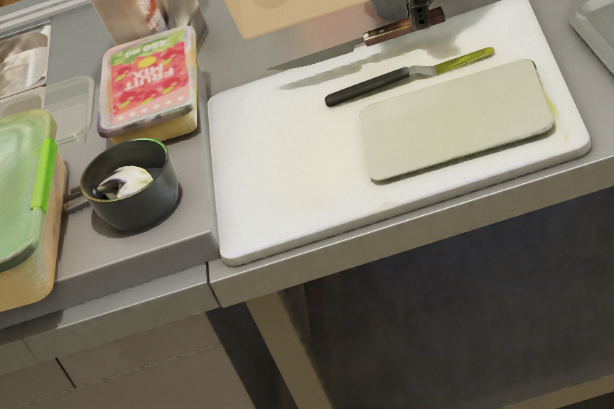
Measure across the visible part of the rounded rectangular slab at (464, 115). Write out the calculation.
Physical span ≈ 20.2 cm
Opposite edges: (363, 145), (544, 92)
Span in pixels = sqrt((544 - 363)^2 + (145 - 92)^2) = 189 px
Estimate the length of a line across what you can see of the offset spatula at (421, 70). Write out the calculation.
Physical span ≈ 20.1 cm
Opposite edges: (324, 99), (493, 49)
Span in pixels = sqrt((493 - 324)^2 + (99 - 49)^2) = 176 px
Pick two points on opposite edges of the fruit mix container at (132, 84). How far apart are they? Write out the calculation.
Physical span ≈ 11.9 cm
Opposite edges: (99, 95), (195, 66)
Span in pixels = sqrt((195 - 99)^2 + (95 - 66)^2) = 100 px
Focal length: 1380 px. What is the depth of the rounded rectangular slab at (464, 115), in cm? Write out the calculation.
Distance = focal length * physical span / span in pixels = 1380 * 20.2 / 189 = 147.5 cm
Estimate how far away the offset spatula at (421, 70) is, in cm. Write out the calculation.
Distance = focal length * physical span / span in pixels = 1380 * 20.1 / 176 = 157.6 cm
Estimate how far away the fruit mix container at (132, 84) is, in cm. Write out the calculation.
Distance = focal length * physical span / span in pixels = 1380 * 11.9 / 100 = 164.2 cm
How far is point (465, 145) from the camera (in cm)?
145.3
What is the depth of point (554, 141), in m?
1.43
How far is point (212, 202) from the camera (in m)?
1.51
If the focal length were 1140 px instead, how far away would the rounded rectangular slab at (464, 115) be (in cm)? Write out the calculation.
Distance = focal length * physical span / span in pixels = 1140 * 20.2 / 189 = 121.8 cm
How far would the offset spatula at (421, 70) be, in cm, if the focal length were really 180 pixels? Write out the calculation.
Distance = focal length * physical span / span in pixels = 180 * 20.1 / 176 = 20.6 cm
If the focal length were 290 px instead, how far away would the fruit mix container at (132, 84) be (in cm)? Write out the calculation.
Distance = focal length * physical span / span in pixels = 290 * 11.9 / 100 = 34.5 cm
